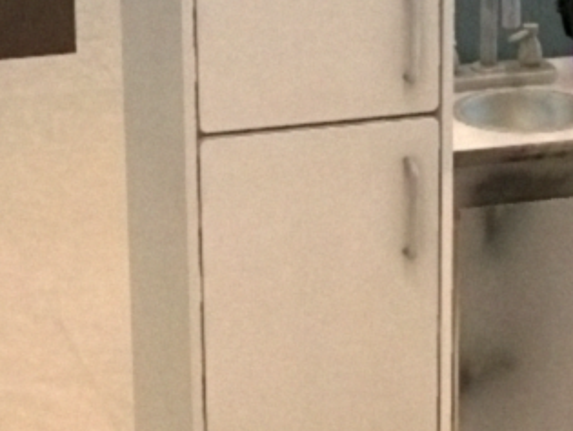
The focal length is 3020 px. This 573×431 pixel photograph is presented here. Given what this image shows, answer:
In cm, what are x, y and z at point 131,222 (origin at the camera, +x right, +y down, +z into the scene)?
(-17.6, 0.8, 342.9)

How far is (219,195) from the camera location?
10.295 feet

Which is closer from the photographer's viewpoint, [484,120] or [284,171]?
[284,171]

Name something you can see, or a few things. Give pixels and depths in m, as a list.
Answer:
- fridge door (335, 375): 3.240 m
- spout (512, 2): 3.323 m
- sink bowl (555, 111): 3.390 m
- cupboard door (546, 328): 3.295 m

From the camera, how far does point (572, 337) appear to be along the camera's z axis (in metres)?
3.31

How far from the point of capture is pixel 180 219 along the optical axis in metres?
3.17

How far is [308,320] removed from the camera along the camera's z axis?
321.1cm

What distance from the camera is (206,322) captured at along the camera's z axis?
3.18 meters

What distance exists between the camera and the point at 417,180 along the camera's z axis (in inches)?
124.40

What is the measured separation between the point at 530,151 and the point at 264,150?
0.30m

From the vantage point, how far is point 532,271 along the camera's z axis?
326.8 cm

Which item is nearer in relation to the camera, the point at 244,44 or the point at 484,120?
the point at 244,44

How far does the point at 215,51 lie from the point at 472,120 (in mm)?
405

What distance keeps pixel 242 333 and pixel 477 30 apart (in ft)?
1.84

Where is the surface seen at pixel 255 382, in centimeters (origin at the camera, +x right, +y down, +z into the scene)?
(-3.3, 17.9, 321.8)

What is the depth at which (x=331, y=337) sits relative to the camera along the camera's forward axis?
322.4 centimetres

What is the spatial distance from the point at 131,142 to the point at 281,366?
0.34 meters
